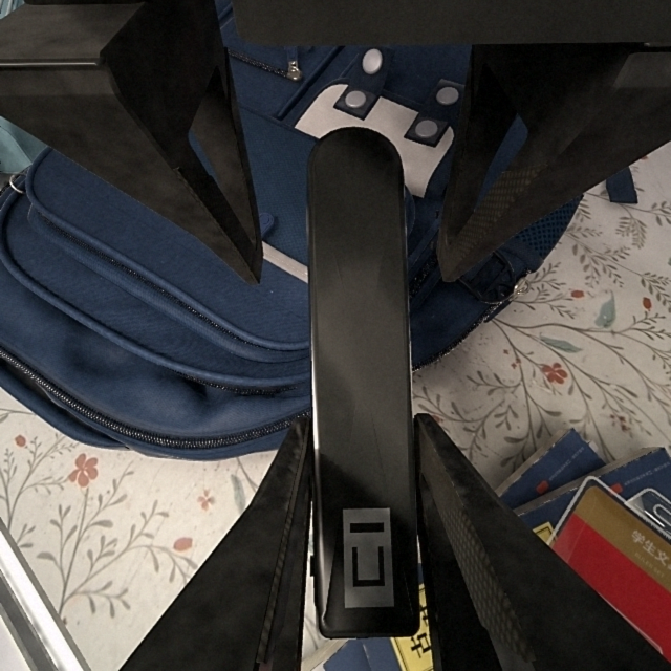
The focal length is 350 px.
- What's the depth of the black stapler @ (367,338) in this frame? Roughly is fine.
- ~9 cm.
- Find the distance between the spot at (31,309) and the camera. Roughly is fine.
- ~20 cm.
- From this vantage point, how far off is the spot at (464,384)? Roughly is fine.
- ~24 cm.
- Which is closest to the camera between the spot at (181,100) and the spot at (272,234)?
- The spot at (181,100).
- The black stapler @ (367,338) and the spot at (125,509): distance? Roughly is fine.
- ~21 cm.
